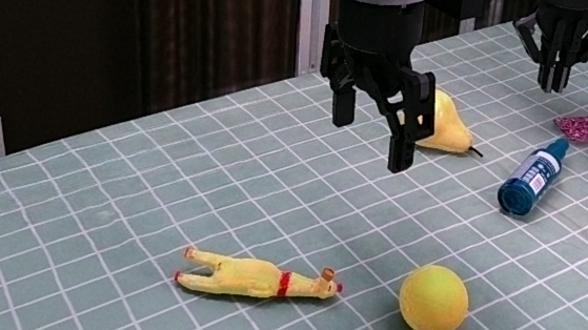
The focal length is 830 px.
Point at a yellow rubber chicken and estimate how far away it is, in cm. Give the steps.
Location: (261, 275)
Edges: (253, 296), (259, 259)
Size in the image = √((259 - 253)² + (296 - 259)²) = 37 px
Physical size ≈ 3.4 cm
Depth = focal length × physical size / size in the image = 830 × 3.4 / 37 = 76.3 cm
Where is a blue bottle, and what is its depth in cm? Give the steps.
Location: (525, 177)
Edges: (518, 166), (547, 190)
Size in the image = √((547 - 518)² + (190 - 166)²) = 38 px
Physical size ≈ 4.2 cm
Depth = focal length × physical size / size in the image = 830 × 4.2 / 38 = 91.7 cm
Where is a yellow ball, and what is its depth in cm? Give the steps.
Location: (436, 288)
Edges: (399, 300), (468, 300)
Size in the image = 468 - 399 = 69 px
Physical size ≈ 6.2 cm
Depth = focal length × physical size / size in the image = 830 × 6.2 / 69 = 74.6 cm
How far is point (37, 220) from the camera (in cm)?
88.7
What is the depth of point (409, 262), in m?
0.86
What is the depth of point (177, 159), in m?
1.01
